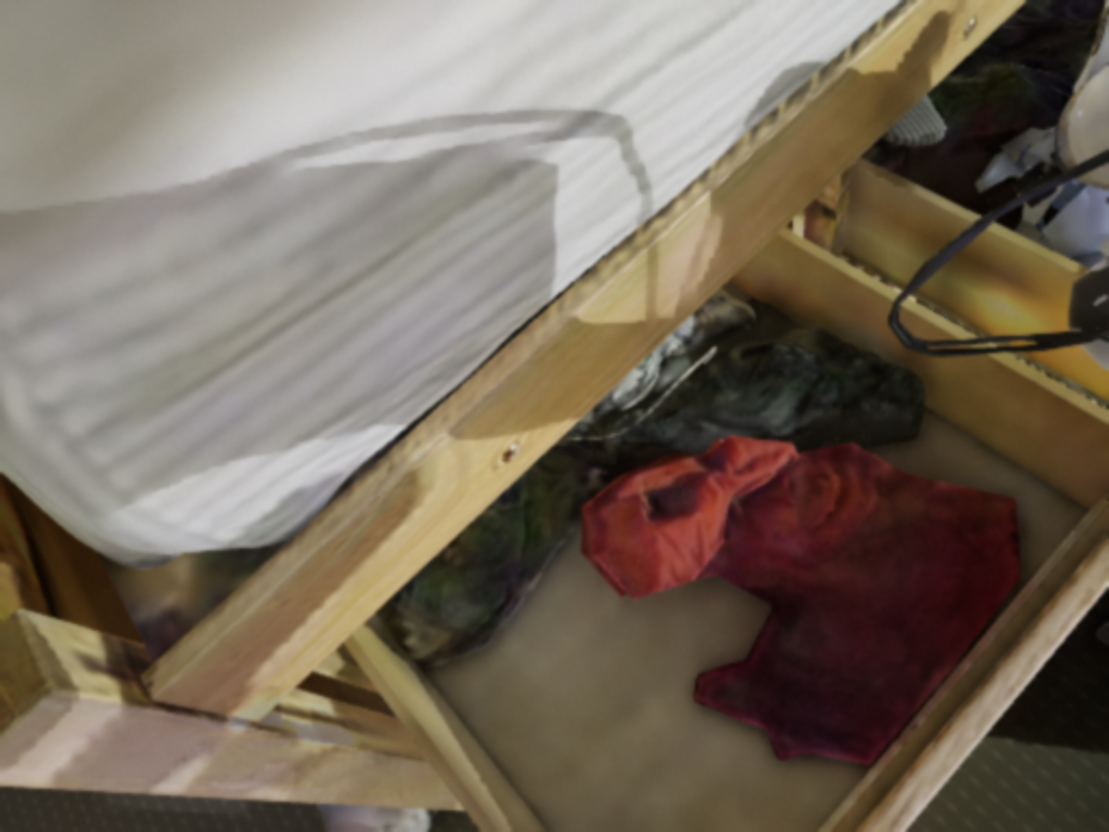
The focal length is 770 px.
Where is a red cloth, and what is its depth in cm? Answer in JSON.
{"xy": [852, 677], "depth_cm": 67.8}
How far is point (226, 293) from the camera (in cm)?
34.2
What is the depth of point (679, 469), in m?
0.709
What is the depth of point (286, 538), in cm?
47.5
